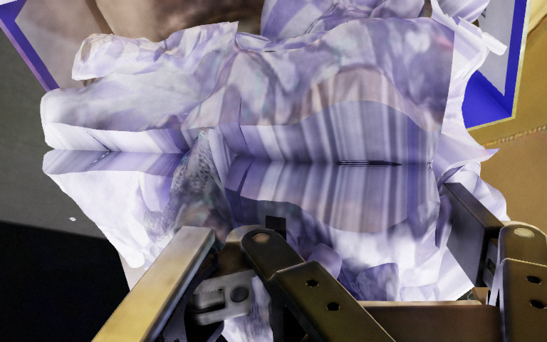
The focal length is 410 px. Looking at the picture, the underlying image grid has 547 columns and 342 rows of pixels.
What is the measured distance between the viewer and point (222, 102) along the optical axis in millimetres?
143

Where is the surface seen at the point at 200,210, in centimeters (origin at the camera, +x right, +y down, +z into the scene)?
(-2.5, 1.4, 14.4)

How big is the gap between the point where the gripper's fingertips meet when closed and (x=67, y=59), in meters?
0.185

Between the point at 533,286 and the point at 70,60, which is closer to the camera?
the point at 533,286

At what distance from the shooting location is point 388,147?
130mm

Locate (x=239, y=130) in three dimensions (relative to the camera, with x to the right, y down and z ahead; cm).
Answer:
(-1.1, -1.4, 14.1)

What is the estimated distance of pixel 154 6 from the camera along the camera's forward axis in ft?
0.825

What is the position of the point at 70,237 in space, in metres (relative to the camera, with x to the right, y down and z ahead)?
(-0.880, 0.288, 1.796)

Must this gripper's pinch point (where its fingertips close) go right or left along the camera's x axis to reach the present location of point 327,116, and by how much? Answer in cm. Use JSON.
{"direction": "left", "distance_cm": 1.9}

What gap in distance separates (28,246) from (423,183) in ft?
6.218

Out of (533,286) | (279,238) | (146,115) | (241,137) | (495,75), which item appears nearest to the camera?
(533,286)

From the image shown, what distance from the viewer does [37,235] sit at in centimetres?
173.2

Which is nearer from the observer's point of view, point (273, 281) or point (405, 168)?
point (273, 281)

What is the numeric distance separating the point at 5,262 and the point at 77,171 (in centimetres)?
175.6

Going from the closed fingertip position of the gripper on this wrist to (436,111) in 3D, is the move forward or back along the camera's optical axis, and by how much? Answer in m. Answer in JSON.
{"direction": "back", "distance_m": 0.042}

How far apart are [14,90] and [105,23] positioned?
1185mm

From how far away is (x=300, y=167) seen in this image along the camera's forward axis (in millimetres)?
142

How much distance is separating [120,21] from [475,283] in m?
0.254

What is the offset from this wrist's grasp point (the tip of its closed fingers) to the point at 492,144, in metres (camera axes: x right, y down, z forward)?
(0.233, -0.045, 0.338)

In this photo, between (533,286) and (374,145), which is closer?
(533,286)

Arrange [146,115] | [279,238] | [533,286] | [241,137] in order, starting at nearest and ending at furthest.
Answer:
[533,286]
[279,238]
[241,137]
[146,115]

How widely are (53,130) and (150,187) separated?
0.190ft

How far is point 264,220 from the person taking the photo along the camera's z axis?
138 millimetres

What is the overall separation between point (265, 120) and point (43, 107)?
105mm

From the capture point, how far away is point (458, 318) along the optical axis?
90 millimetres

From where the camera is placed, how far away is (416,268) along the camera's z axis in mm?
140

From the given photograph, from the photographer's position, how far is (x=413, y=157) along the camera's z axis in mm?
132
